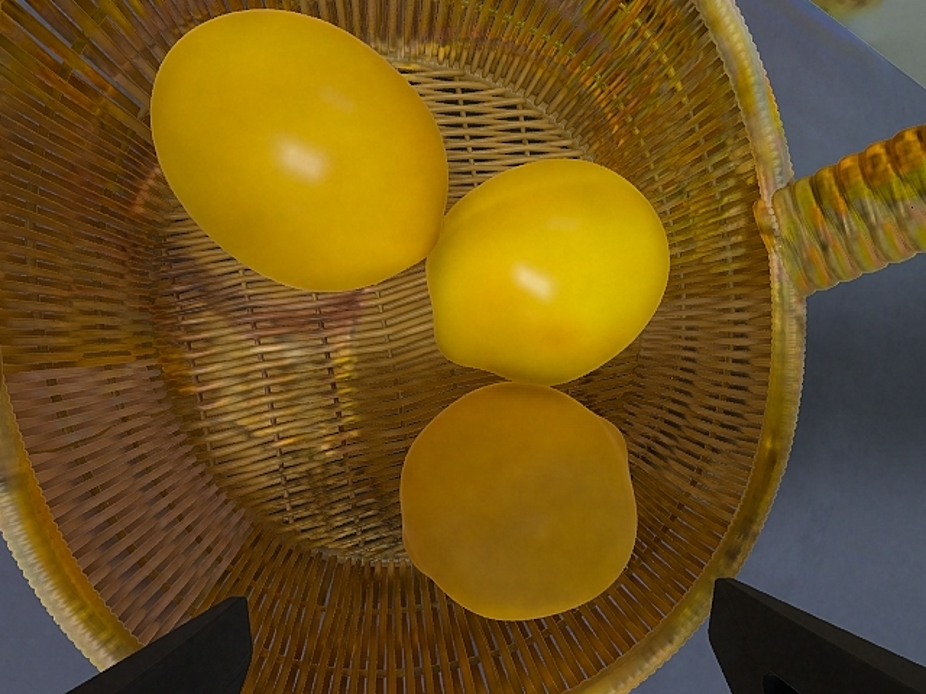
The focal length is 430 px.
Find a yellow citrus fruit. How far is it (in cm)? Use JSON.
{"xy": [511, 485], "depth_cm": 11.9}
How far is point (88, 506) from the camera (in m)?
0.116
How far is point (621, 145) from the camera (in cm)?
18.5
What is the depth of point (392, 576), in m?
0.181
